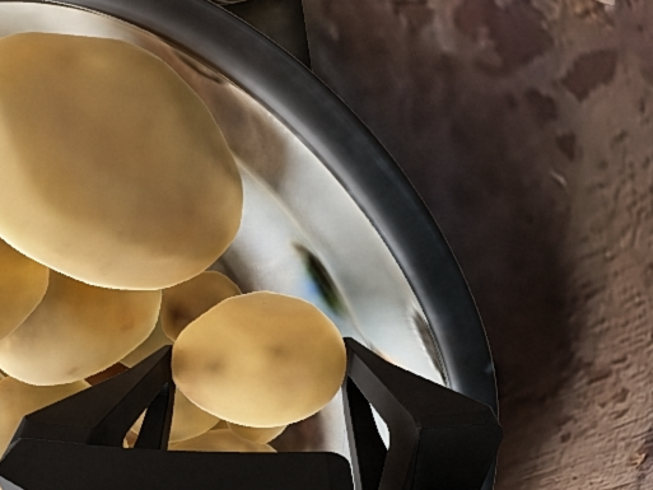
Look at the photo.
Input: How much distance lies between the peeled potato at x=297, y=354 and the point at x=418, y=89, point to point?
Output: Close to 11.1 centimetres.
Input: Which of the two, the peeled potato at x=297, y=354 or the point at x=385, y=344, is further from the camera?
Output: The point at x=385, y=344 lies farther out.
Input: How far does the point at x=190, y=105 sit from the point at x=615, y=110?
Output: 15.9 centimetres
Input: Do you think the point at x=190, y=105 or the point at x=295, y=275 is closer to the camera?
Output: Going with the point at x=190, y=105.
Input: From the viewpoint of this shot, is the point at x=615, y=110 under 40 centimetres away? True or false?
Output: true
Input: Give me the depth of the point at x=401, y=467.
Output: 10.1 centimetres from the camera.
